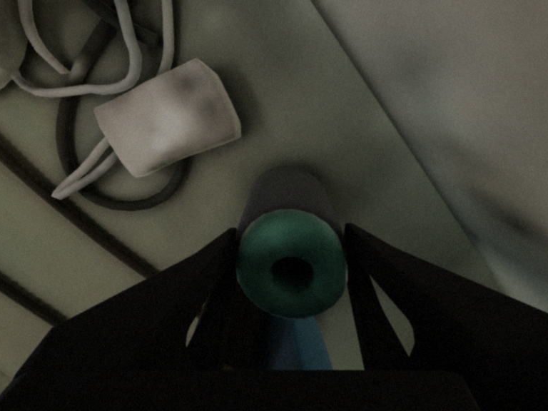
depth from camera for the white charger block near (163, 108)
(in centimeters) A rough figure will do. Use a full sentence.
The z-distance from the camera to the white charger block near (163, 108) is 16 cm.
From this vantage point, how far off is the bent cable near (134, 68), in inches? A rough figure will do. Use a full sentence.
The depth of the bent cable near (134, 68) is 7 in.
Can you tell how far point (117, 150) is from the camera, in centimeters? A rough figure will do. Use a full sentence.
Seen from the camera, point (117, 150) lies at a depth of 17 cm.
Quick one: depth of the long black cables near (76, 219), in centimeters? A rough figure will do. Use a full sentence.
The long black cables near (76, 219) has a depth from the camera of 20 cm.
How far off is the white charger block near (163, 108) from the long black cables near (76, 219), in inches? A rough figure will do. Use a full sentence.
As the crow flies, the long black cables near (76, 219) to the white charger block near (163, 108) is 4 in.
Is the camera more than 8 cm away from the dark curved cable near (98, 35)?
yep
